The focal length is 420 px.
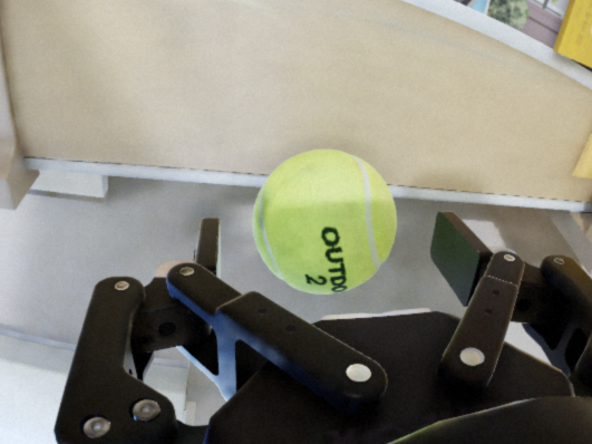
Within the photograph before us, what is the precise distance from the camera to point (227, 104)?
0.19 metres

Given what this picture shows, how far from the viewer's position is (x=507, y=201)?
0.805 feet

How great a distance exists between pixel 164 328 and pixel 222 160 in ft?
0.38

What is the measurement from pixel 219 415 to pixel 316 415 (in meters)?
0.02

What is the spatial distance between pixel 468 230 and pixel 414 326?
6.3 cm

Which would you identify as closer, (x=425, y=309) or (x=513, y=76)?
(x=425, y=309)

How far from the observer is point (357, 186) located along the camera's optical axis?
0.17 m

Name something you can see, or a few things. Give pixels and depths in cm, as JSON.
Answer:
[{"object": "green ball", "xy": [327, 241], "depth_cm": 16.4}]

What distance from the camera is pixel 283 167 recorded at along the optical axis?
18.1cm

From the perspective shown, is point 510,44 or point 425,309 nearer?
point 425,309

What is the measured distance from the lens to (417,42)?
0.18 metres

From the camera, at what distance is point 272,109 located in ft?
0.64

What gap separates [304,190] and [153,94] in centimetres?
8.4

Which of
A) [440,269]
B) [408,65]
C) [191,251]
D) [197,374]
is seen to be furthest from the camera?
[191,251]

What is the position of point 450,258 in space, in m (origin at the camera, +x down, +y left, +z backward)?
(0.014, -0.059, -0.155)

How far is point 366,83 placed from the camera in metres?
0.19

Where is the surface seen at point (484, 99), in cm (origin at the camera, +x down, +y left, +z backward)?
(-6.0, -9.9, -19.9)

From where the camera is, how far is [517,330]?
0.31 m
